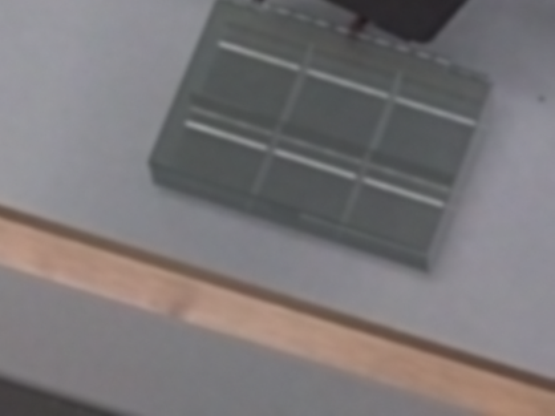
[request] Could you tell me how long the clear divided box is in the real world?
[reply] 0.2 metres
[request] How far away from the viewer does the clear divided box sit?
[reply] 3.2 metres
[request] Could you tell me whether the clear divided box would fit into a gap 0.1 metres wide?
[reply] no
